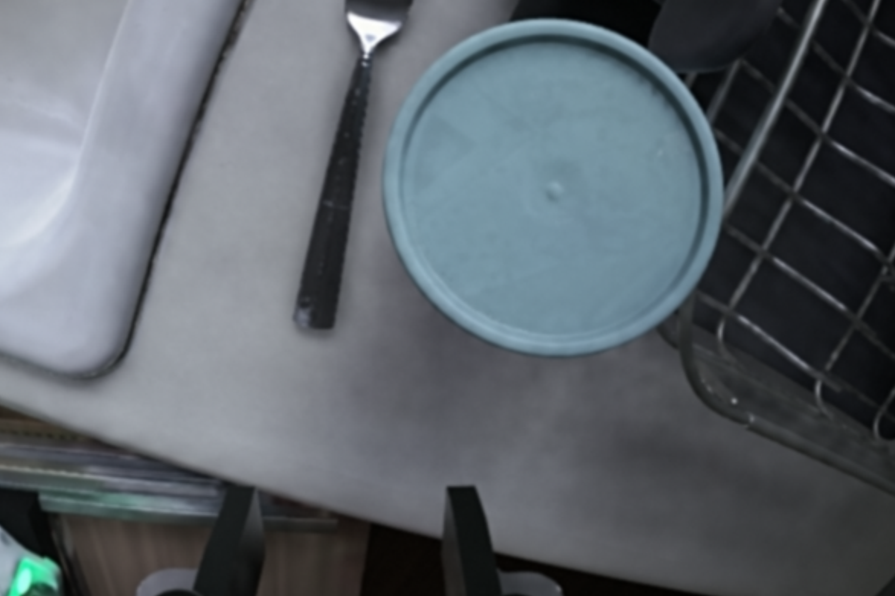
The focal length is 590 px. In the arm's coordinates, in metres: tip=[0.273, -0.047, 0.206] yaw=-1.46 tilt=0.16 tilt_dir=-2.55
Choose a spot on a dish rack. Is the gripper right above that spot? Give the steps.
Dish rack: pixel (715, 38)
Where the gripper would land: (339, 290)
Error right in the image ≈ 0.081 m
Error up in the image ≈ 0.114 m
Image right, in the arm's axes = (cos(yaw), sin(yaw)) = (cos(-1.46), sin(-1.46)) = (0.111, -0.994)
Image up, in the arm's axes = (-sin(yaw), cos(yaw)) = (0.994, 0.111)
Move = error right * image right + error up * image up = 0.081 * (0.111, -0.994) + 0.114 * (0.994, 0.111) = (0.122, -0.068) m
Goal = tip + move = (0.273, -0.047) + (0.122, -0.068) = (0.395, -0.115) m
Distance to move = sqrt(0.122^2 + (-0.068)^2) = 0.140 m
Lined up (within 0.02 m)? 0.140 >= 0.02, so no
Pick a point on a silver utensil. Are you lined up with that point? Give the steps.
Silver utensil: pixel (381, 16)
Where the gripper would land: (339, 290)
Error right in the image ≈ 0.018 m
Error up in the image ≈ 0.119 m
Image right, in the arm's axes = (cos(yaw), sin(yaw)) = (cos(-1.46), sin(-1.46)) = (0.111, -0.994)
Image up, in the arm's axes = (-sin(yaw), cos(yaw)) = (0.994, 0.111)
Move = error right * image right + error up * image up = 0.018 * (0.111, -0.994) + 0.119 * (0.994, 0.111) = (0.120, -0.005) m
Goal = tip + move = (0.273, -0.047) + (0.120, -0.005) = (0.393, -0.052) m
Distance to move = sqrt(0.120^2 + (-0.005)^2) = 0.120 m
Lined up (within 0.02 m)? 0.120 >= 0.02, so no
